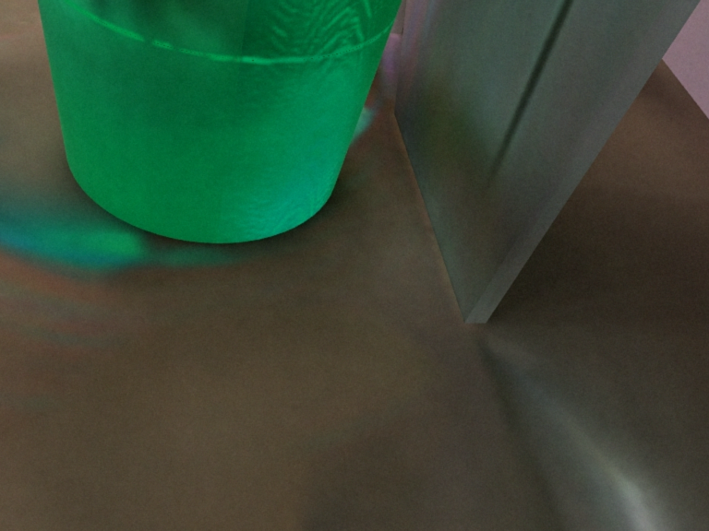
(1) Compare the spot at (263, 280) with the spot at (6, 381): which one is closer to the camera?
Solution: The closer one is the spot at (6, 381).
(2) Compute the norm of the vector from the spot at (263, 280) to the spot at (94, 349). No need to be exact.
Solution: approx 11 cm
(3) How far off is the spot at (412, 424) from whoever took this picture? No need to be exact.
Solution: I'd estimate 43 cm.
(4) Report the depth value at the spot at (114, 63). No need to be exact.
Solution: 40 cm, roughly.
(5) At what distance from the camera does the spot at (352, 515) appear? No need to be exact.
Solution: Approximately 39 cm.
